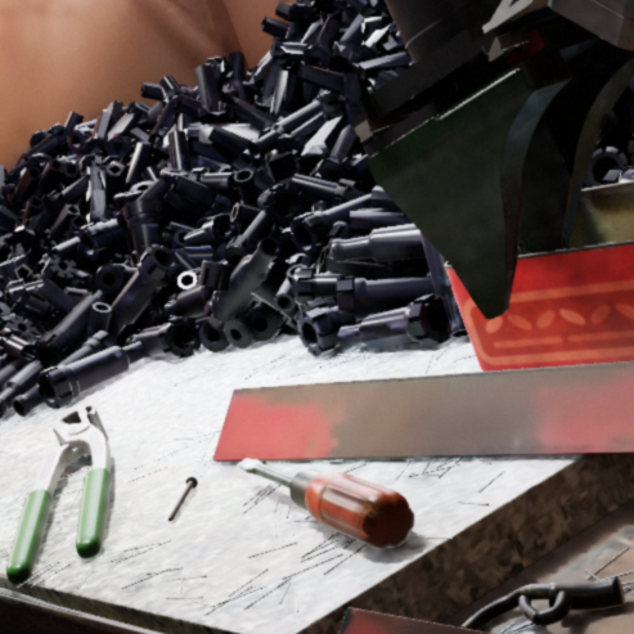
- distance camera to the angled metal strip at (461, 404) (cm): 73.0
- distance from camera to the green handled pliers at (89, 536) (cm): 77.7
- camera-to-surface at (347, 53) distance (cm): 121.8
- depth at the surface at (614, 279) (cm): 74.5
- camera range to the surface at (319, 76) (cm): 115.4
- the surface at (135, 37) depth (cm): 157.7
- 3D dist the angled metal strip at (461, 404) to the green handled pliers at (89, 536) (cm): 16.8
